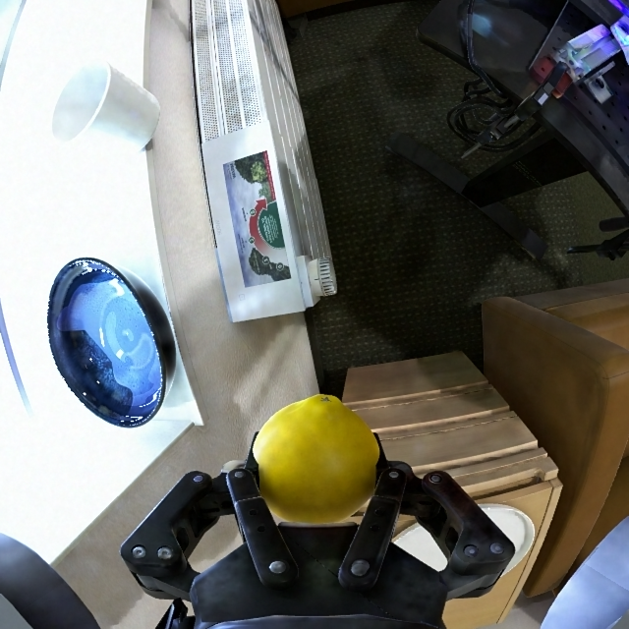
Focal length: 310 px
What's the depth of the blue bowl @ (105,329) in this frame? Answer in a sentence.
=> By my estimate, the blue bowl @ (105,329) is 32.4 cm from the camera.
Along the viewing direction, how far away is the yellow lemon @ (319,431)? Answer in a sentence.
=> The yellow lemon @ (319,431) has a depth from the camera of 13.2 cm.
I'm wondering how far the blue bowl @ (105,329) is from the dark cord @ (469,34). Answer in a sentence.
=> The straight-line distance between the dark cord @ (469,34) and the blue bowl @ (105,329) is 55.2 cm.
